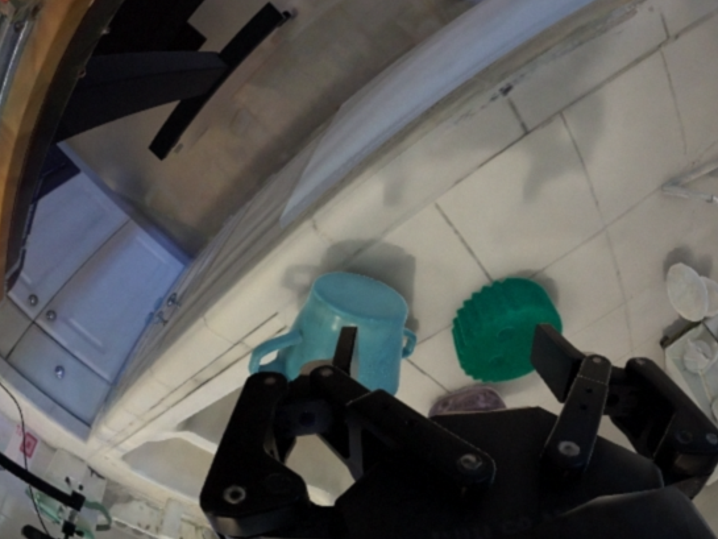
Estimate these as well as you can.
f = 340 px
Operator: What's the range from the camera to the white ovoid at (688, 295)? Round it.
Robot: It's about 0.21 m away.
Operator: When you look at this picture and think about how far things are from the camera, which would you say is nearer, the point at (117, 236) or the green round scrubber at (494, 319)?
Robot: The green round scrubber at (494, 319) is the nearer one.
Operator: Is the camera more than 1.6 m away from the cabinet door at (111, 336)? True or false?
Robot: False.
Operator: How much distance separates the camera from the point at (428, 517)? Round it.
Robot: 0.06 m, roughly.
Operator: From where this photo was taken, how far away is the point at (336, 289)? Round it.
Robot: Roughly 0.23 m from the viewpoint.
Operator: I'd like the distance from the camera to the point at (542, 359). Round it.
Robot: I'd say 0.14 m.
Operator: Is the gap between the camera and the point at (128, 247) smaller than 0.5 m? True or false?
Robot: False.
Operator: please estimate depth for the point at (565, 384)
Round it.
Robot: Looks like 0.11 m.
